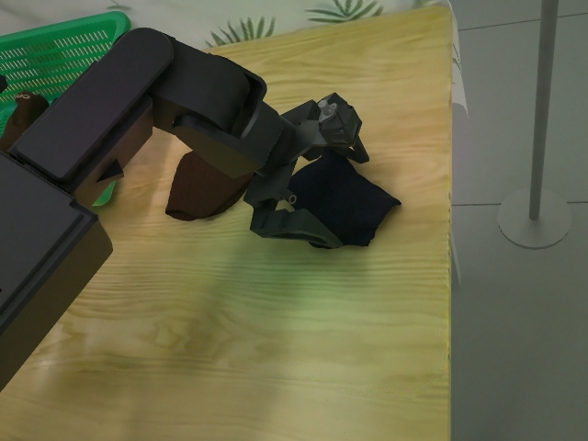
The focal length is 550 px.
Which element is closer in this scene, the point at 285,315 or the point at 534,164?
the point at 285,315

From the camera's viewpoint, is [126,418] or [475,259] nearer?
[126,418]

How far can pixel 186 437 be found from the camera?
53.4 centimetres

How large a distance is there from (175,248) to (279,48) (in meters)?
0.32

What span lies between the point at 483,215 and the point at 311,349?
0.93 m

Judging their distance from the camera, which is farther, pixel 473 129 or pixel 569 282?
pixel 473 129

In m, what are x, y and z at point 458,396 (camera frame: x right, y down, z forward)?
(0.351, 0.374, 1.161)

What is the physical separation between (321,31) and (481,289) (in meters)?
0.77

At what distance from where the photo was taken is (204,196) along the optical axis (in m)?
0.66

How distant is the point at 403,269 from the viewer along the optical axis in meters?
0.54

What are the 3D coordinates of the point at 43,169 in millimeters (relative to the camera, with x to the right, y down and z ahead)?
(-179, -36, 390)

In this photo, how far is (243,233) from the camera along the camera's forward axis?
0.63 m

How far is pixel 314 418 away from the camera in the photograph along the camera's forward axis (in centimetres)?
50.2

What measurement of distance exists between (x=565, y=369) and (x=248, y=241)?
0.83m

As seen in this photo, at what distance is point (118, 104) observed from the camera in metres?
0.42

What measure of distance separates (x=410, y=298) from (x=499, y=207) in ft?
2.96

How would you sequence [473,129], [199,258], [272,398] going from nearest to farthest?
1. [272,398]
2. [199,258]
3. [473,129]

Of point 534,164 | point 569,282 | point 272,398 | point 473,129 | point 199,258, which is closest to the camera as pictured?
point 272,398

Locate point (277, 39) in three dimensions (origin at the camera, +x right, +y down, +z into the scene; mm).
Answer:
(-23, -254, 765)

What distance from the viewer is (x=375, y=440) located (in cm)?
47.6

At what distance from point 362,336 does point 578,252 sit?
900mm

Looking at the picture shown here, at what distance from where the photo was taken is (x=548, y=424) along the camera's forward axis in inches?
42.64

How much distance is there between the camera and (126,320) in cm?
62.4
